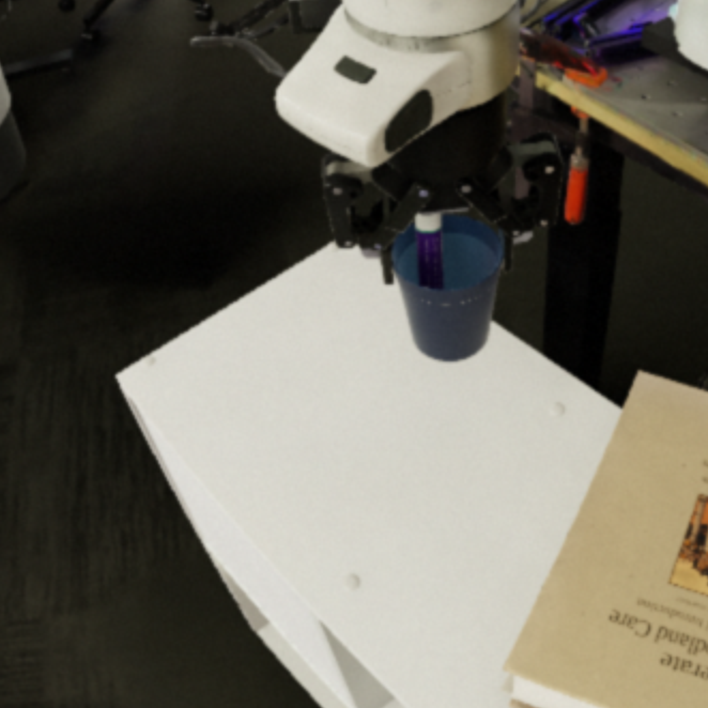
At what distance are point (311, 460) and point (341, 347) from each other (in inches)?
4.91

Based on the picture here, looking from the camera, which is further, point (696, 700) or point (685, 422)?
point (685, 422)

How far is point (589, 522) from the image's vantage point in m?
0.48

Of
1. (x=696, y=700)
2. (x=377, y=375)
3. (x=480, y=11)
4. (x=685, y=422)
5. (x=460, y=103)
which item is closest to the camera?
(x=480, y=11)

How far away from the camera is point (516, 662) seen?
1.416ft

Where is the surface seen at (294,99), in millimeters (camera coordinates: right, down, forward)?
(-29, -118, 367)

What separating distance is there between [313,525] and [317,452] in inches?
2.71

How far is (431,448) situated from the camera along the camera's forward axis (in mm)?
660

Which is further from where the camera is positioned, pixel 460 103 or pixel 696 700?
pixel 696 700

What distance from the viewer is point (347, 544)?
61.0 centimetres

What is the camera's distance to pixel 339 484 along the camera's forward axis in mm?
647

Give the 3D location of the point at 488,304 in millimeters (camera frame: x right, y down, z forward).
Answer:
(90, -32, 542)

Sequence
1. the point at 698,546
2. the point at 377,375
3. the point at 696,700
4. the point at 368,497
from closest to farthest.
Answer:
the point at 696,700 < the point at 698,546 < the point at 368,497 < the point at 377,375

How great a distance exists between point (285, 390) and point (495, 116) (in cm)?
37.3

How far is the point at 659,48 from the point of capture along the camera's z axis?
2.381 ft

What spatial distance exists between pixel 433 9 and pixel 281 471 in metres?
0.42

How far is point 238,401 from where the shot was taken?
0.71 meters

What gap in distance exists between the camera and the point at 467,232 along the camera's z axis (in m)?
0.56

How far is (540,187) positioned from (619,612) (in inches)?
10.05

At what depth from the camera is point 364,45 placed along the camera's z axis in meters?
0.36

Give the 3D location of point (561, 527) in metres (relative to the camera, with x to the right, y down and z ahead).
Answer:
(0.153, 0.134, 0.596)

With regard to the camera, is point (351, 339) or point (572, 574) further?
point (351, 339)

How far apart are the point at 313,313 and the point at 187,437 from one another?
0.17m
